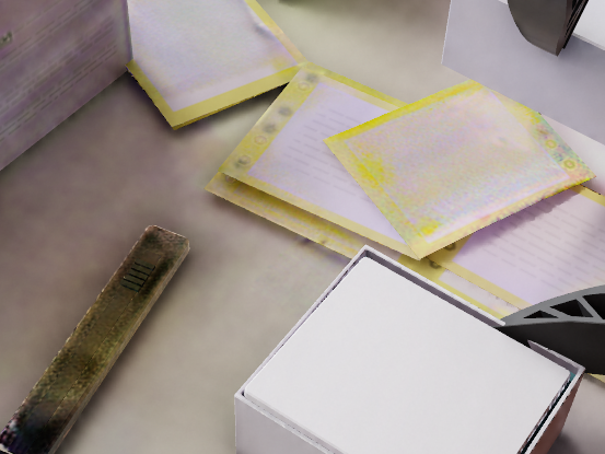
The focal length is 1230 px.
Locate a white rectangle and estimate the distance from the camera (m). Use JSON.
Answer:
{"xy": [376, 350], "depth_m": 0.442}

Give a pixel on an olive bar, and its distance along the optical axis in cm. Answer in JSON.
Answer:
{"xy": [46, 419], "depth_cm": 46.4}

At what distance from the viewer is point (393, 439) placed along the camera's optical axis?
1.370ft

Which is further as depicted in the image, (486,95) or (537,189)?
(486,95)

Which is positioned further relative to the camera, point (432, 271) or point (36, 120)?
point (36, 120)

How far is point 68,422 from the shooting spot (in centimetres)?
46.5

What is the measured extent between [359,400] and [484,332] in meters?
0.057

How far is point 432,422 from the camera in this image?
0.423 m

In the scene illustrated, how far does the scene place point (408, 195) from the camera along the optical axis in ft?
1.758

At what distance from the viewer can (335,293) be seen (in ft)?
1.504

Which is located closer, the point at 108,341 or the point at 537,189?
the point at 108,341

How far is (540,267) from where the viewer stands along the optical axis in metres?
0.520

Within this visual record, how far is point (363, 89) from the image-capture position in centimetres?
58.2

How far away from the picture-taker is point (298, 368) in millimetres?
435

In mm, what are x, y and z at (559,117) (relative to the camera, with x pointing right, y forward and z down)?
(102, 481, -43)

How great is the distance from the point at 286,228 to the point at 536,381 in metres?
0.142

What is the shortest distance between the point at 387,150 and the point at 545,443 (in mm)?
164

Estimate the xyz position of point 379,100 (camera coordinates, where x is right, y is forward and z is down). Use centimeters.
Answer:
(3.6, 57.5, -5.9)

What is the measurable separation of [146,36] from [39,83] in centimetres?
7.6
